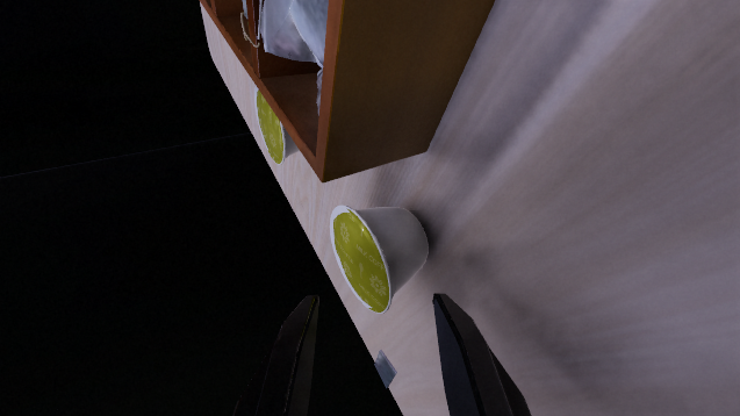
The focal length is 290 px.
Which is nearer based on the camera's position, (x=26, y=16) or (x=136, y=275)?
(x=136, y=275)

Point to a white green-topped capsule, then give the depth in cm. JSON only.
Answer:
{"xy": [388, 232], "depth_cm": 12.3}

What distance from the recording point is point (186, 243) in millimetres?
1007

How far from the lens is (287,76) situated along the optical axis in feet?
0.420

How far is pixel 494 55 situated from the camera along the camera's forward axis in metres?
0.087

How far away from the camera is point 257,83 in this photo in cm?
12.6

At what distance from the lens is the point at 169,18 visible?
127.0cm

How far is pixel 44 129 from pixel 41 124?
1.9 cm

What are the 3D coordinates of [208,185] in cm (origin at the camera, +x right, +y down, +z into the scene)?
(-64.9, -9.2, 115.7)

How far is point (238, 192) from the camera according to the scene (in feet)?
3.854

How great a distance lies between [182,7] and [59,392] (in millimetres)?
1453

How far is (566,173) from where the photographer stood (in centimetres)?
8.1

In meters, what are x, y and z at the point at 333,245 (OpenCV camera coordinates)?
(-0.020, 0.020, 0.156)

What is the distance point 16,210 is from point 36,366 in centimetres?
54.2

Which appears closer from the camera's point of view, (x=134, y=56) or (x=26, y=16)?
(x=26, y=16)

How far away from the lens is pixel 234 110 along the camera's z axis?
152.8 centimetres

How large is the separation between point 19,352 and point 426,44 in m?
1.217

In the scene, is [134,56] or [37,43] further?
[134,56]
